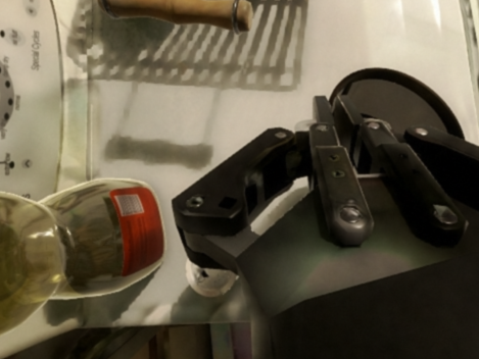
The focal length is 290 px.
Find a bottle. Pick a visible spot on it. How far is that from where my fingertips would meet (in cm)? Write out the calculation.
Where the fingertips would meet: pixel (330, 108), depth ≈ 16.8 cm
Bottle: pixel (104, 227), depth ≈ 22.3 cm
Forward = object depth − fingertip depth = 22.3 − 16.8 = 5.5 cm
Right of the fingertips ≈ -16.6 cm
Down from the fingertips ≈ 8.4 cm
Distance = √(forward² + right² + down²) = √(5.5² + (-16.6)² + 8.4²) = 19.4 cm
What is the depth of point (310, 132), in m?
0.12
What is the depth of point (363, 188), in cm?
9.5
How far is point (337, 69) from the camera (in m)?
0.31
